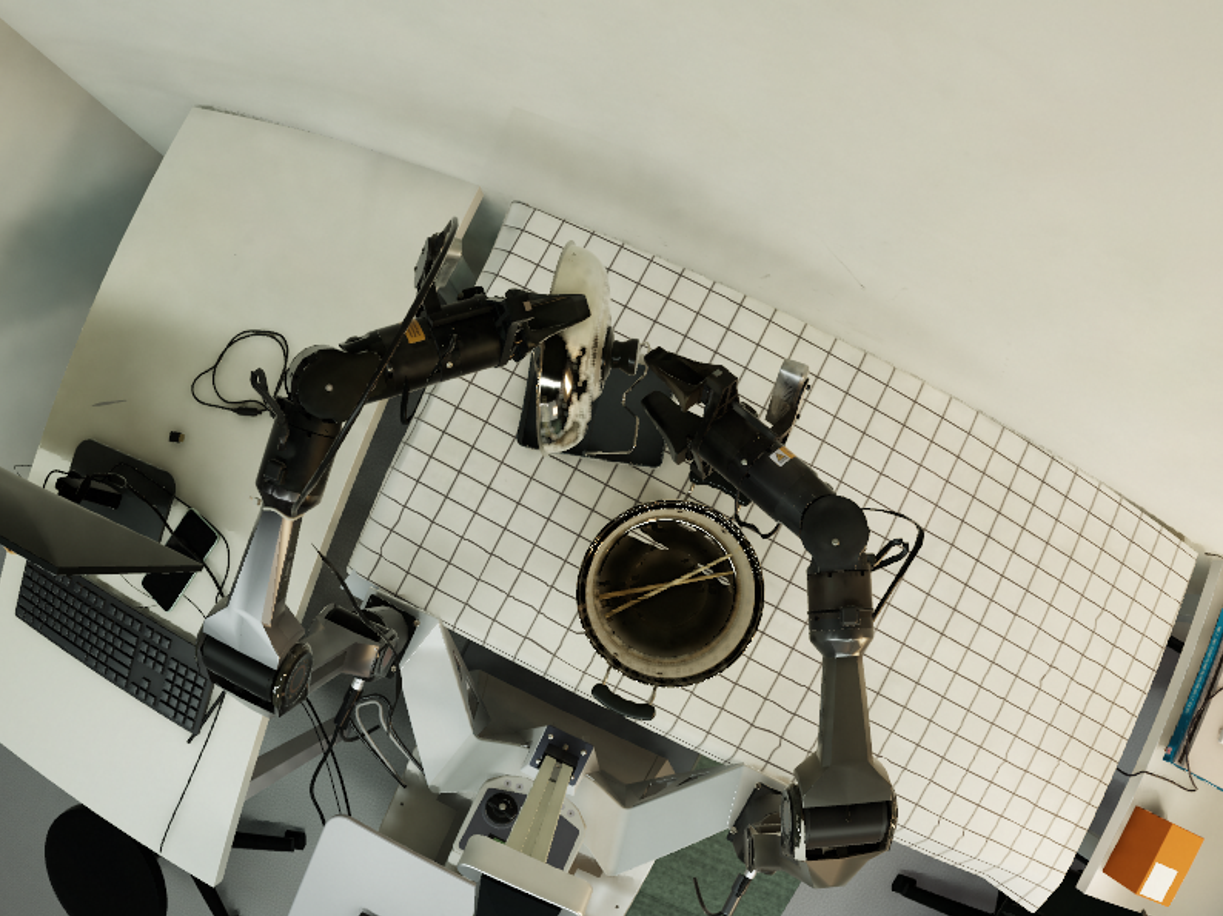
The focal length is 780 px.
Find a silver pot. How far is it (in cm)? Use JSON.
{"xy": [660, 655], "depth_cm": 104.6}
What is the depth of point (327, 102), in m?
0.948
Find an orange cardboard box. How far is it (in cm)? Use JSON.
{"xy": [1152, 844], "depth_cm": 92.8}
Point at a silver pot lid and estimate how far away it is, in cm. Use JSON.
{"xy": [583, 350], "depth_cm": 66.2}
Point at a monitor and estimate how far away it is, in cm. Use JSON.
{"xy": [127, 524], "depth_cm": 106.5}
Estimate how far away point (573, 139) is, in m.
0.815
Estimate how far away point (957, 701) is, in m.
1.031
